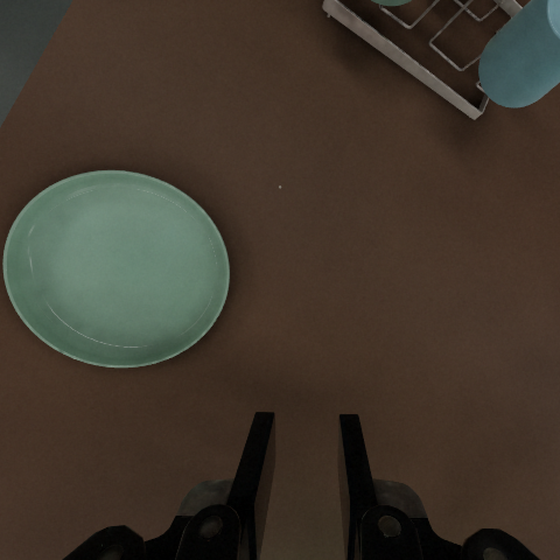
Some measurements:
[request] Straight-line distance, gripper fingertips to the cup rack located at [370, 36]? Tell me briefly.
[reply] The cup rack located at [370, 36] is 38.4 cm away.
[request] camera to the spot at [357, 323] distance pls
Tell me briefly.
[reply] It's about 38.2 cm away.
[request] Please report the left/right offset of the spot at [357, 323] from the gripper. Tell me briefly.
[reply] I'd say 5.5 cm right.
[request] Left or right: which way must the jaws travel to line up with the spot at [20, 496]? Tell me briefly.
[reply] Easy: left.
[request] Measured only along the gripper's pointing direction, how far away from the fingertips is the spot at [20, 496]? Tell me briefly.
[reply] Roughly 15.3 cm ahead of the tips.
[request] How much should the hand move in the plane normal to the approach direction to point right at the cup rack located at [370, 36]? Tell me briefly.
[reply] It's 6.1 cm right and 26.2 cm up.
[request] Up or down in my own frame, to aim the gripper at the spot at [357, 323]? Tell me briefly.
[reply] Move the gripper down.
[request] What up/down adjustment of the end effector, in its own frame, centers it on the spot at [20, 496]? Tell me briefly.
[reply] 19.4 cm down relative to the gripper axis.
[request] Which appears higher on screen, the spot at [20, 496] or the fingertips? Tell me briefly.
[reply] The fingertips are higher in the camera image.
